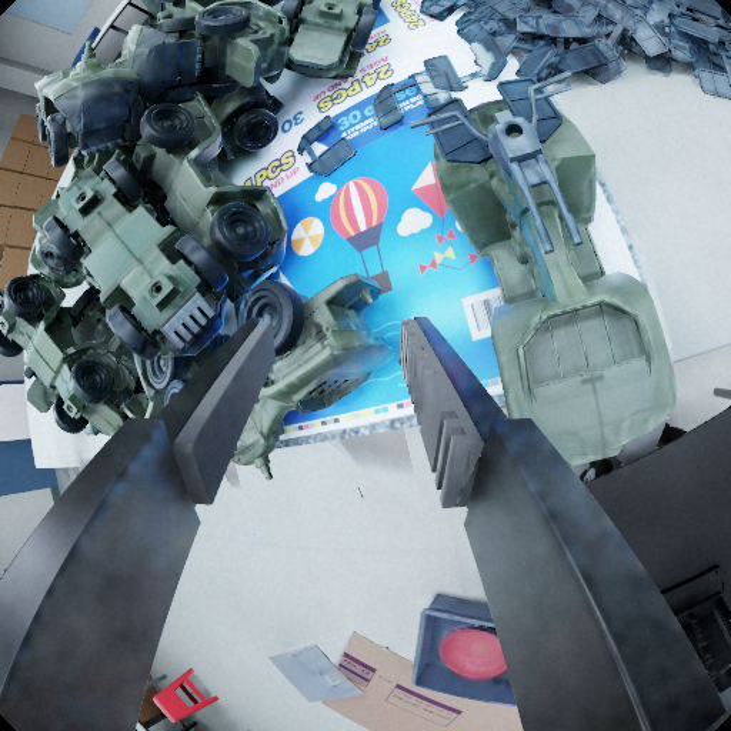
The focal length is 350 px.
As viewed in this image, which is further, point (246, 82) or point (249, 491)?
point (249, 491)

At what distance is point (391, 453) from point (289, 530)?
567 mm

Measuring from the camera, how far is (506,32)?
0.18 meters

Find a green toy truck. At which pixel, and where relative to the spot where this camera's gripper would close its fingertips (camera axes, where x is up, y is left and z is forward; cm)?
[116, 224], offset (9.7, 17.7, 10.5)

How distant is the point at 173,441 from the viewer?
0.133 ft

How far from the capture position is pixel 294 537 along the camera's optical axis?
3.968ft

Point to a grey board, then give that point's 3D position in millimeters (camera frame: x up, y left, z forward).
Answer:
[320,676], at (-1471, 213, 1181)

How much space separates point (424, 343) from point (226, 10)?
1.053 feet

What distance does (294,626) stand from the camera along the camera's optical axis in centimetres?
124.3

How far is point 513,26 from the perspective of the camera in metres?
0.17

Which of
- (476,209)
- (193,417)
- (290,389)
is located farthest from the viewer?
(290,389)

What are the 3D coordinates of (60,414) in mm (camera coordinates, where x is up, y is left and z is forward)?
(-50, 309, 256)

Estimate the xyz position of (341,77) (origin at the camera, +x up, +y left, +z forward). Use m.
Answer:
(0.268, 0.022, 0.247)

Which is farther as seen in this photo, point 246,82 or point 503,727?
point 503,727

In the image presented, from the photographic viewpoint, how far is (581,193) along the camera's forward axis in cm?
13.9

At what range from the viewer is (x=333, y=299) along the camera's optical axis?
0.632ft

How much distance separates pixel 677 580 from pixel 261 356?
2.590ft

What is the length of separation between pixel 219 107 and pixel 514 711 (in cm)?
178.9

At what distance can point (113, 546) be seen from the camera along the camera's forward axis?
0.03 meters
